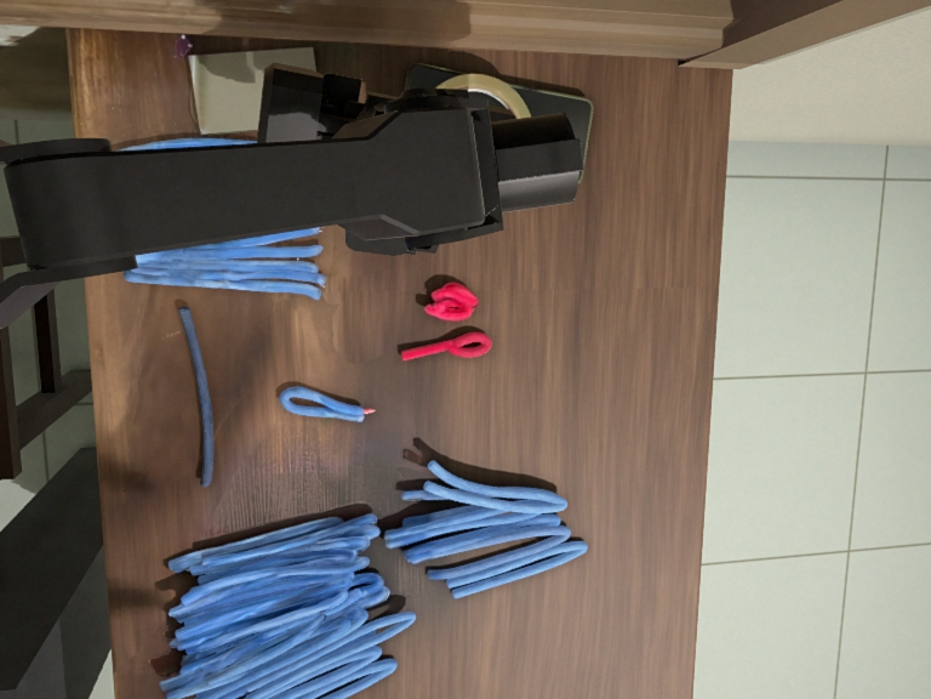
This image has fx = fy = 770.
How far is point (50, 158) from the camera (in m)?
0.269
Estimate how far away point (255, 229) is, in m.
0.326
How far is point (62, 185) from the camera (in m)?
0.270
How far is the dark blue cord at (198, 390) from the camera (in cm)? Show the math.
True size ≈ 15.2 cm
Endpoints: (188, 307), (210, 484)
Size in the image = √((210 - 188)² + (484 - 307)²) = 178 px
Depth = focal length · true size / size in the image = 770 · 15.2 / 178 = 65.8 cm
